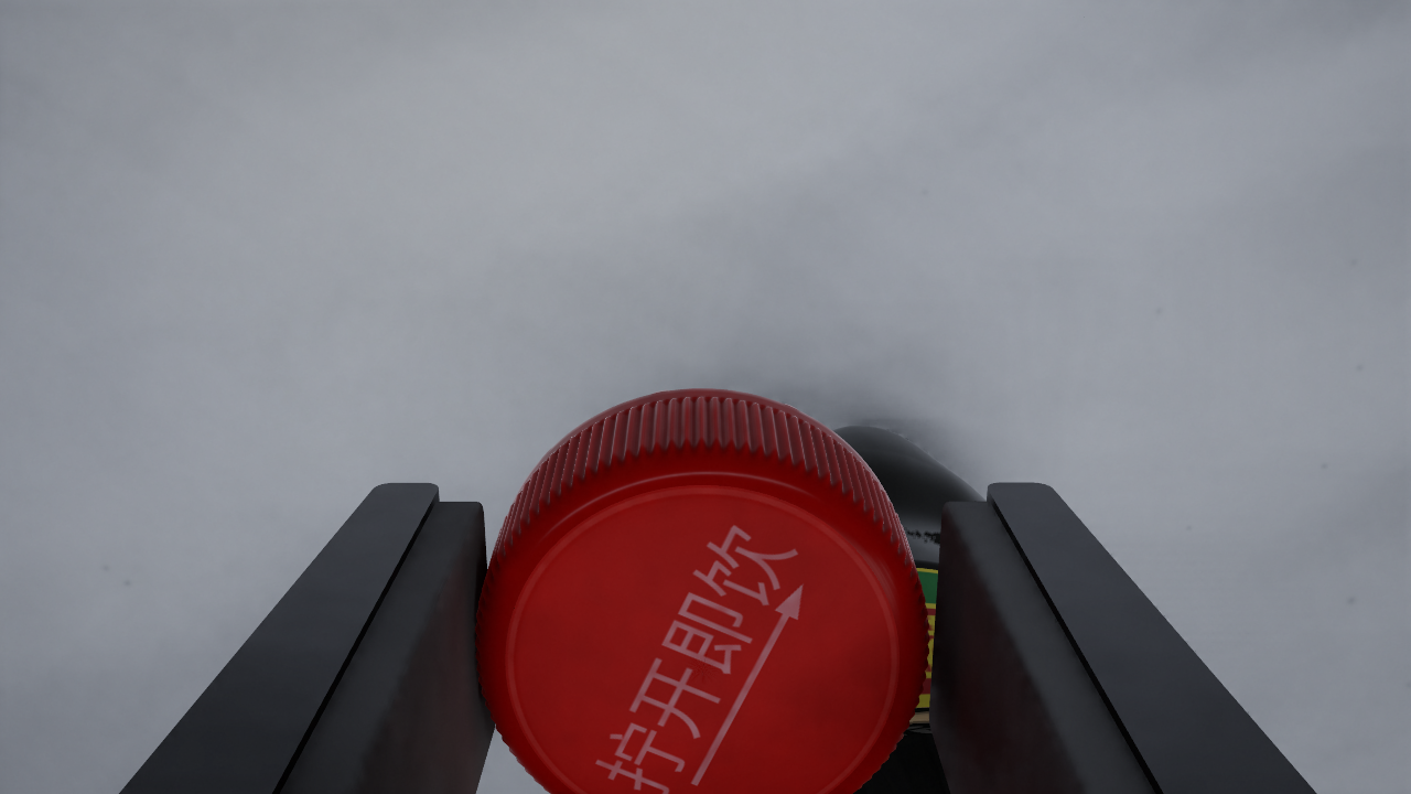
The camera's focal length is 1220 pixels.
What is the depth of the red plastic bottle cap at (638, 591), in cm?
7.7
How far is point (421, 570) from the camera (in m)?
0.07
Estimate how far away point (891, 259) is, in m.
0.21
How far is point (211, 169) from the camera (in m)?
0.20
